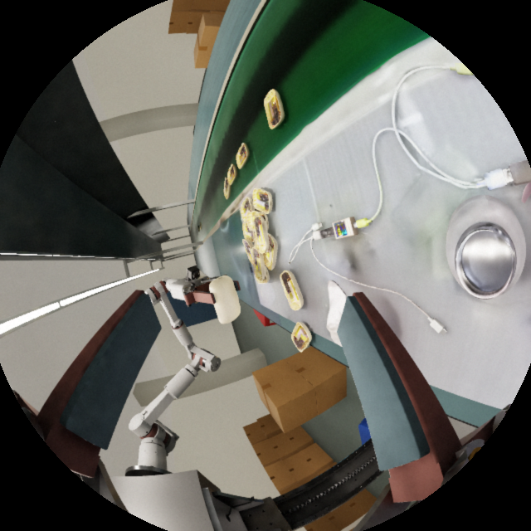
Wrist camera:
In this image, how far are the gripper's fingertips from the cream rounded tray seen at x=262, y=237?
Answer: about 41.6 centimetres
How far ahead, along the approach direction, is the white usb cable seen at x=363, y=223 from the gripper fingers?
Answer: about 16.4 centimetres
What's the left-right, up-down, front-back correction to get the jaws on pixel x=413, y=127?
Answer: right 16.8 centimetres, up 12.5 centimetres, forward 11.3 centimetres
Specify the displacement of the fingertips to pixel x=308, y=84, resolved along the gripper's left-right, up-down and forward-back axes.
Answer: right 8.6 centimetres, up 23.7 centimetres, forward 29.3 centimetres
Teleop check — nudging the hand 26 centimetres forward, would it still be short of pixel x=387, y=246? Reply YES or NO.
Answer: NO
Find the left/right offset of the white usb cable seen at x=363, y=223 relative to the tips of the gripper.
Answer: right 13.9 centimetres
